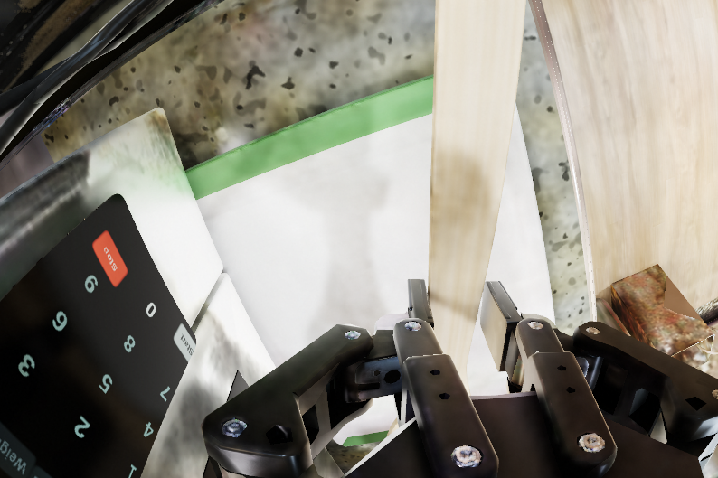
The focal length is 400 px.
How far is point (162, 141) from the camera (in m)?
0.167
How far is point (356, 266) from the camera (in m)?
0.223
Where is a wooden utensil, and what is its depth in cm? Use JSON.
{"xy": [485, 122], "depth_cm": 12.3}
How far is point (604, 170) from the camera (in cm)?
116.1
